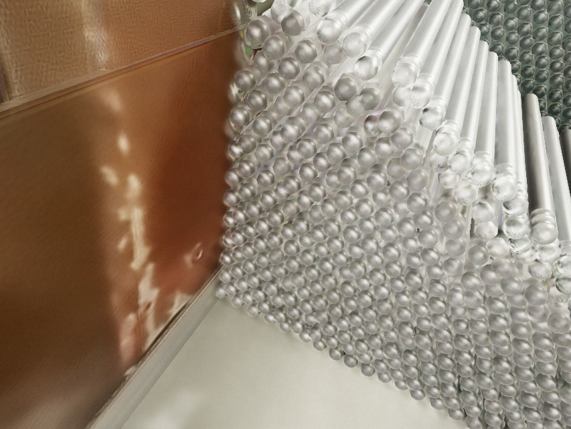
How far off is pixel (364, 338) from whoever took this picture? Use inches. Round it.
Pixel (364, 338) appears at a camera distance of 9 in.
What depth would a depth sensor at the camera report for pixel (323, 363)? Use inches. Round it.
The camera is separated from pixel (323, 363) by 10 in.
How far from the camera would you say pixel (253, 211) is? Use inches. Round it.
The image puts pixel (253, 211) at a depth of 8 in.
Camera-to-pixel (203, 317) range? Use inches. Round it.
From the viewpoint of this photo, pixel (203, 317) is 10 in away.
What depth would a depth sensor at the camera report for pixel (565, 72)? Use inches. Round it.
From where the picture was taken, pixel (565, 72) is about 11 in away.
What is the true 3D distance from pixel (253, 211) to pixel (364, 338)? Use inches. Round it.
The segment joining pixel (253, 211) and pixel (364, 338) has a length of 4 in.
